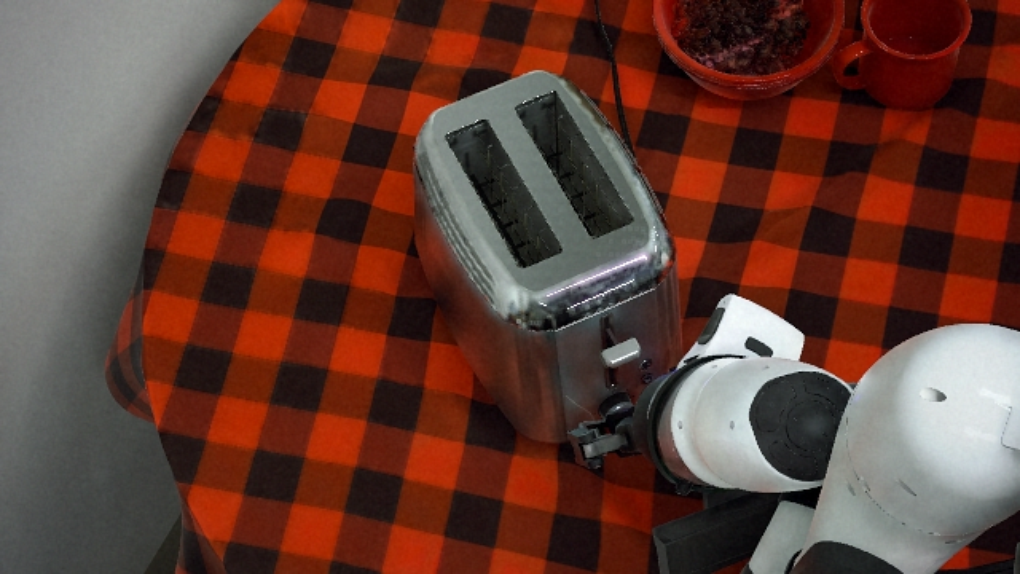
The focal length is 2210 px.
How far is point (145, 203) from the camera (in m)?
2.08
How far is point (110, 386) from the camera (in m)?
1.94
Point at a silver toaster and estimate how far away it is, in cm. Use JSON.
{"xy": [545, 308], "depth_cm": 159.3}
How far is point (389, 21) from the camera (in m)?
1.97
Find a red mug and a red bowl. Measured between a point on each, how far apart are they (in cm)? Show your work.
Red mug: at (917, 67), depth ≈ 184.4 cm
Red bowl: at (824, 29), depth ≈ 189.6 cm
Gap in the image plane ≈ 7.9 cm
Depth gap = 189.6 − 184.4 = 5.2 cm
Straight-line distance = √(gap in the image plane² + depth gap²) = √(7.9² + 5.2²) = 9.5 cm
